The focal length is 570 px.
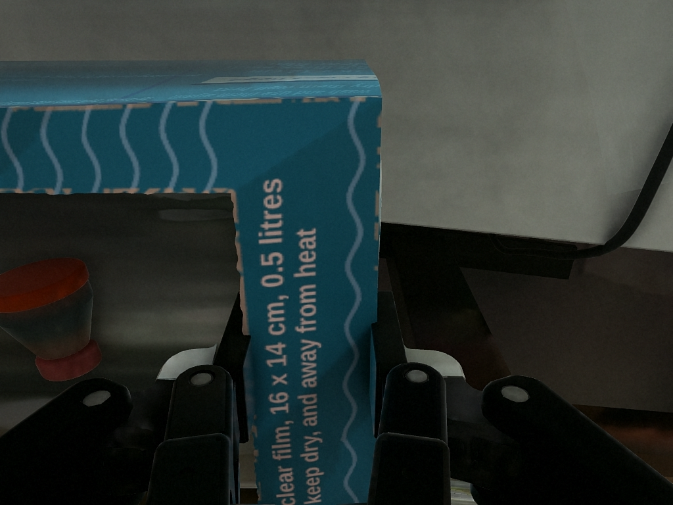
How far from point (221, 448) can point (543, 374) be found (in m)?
1.356

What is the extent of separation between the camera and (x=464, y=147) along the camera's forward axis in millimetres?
352

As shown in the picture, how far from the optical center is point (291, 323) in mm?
133

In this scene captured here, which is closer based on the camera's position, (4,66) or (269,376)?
(269,376)

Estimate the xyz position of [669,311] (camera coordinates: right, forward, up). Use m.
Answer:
(0.735, 1.255, -0.130)

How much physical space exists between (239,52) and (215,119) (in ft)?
0.764

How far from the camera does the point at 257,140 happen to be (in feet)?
0.385

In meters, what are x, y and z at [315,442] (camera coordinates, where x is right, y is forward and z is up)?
(-0.006, 0.148, -0.049)

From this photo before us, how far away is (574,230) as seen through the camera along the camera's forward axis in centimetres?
37.4

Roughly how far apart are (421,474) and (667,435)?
2.046ft

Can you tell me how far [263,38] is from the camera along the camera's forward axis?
32.6cm

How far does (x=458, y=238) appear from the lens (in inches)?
42.73

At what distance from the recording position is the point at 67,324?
0.156 m

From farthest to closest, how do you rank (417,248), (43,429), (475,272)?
1. (475,272)
2. (417,248)
3. (43,429)

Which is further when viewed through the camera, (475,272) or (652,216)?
(475,272)

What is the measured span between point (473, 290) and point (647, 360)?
1.496 ft

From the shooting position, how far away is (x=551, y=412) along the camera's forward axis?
103mm
